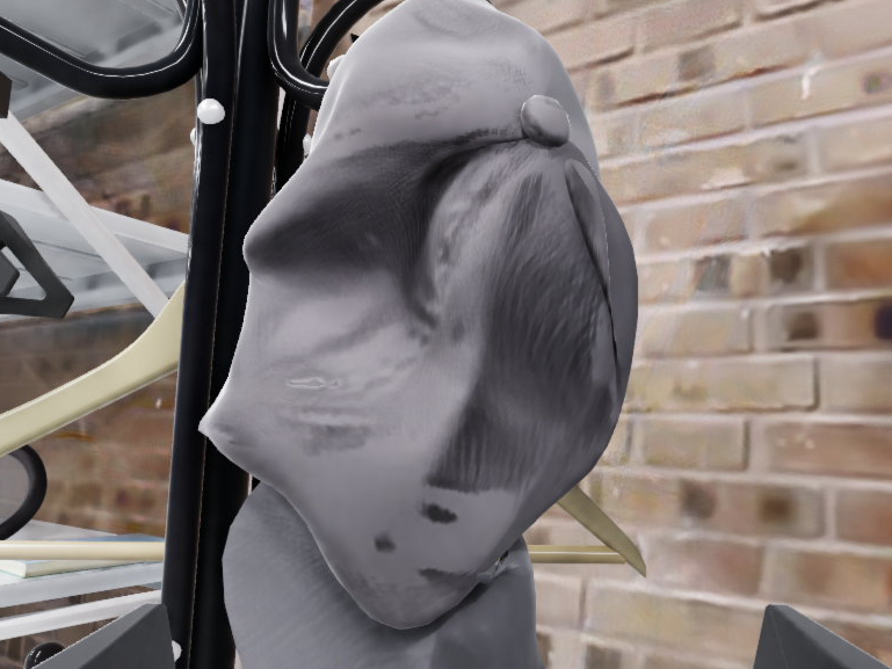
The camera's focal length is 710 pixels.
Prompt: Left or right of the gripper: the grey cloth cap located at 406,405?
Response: Confirmed: left.

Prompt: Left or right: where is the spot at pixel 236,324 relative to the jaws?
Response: Hmm, left.

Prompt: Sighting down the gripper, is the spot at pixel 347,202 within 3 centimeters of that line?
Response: no

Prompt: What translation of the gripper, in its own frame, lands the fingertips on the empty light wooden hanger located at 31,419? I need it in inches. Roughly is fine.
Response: It's 9 inches to the left, 4 inches down and 10 inches forward in the gripper's frame.

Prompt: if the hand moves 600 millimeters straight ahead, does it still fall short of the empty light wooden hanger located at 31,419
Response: no

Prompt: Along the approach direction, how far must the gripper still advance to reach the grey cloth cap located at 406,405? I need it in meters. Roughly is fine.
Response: Looks like 0.10 meters.

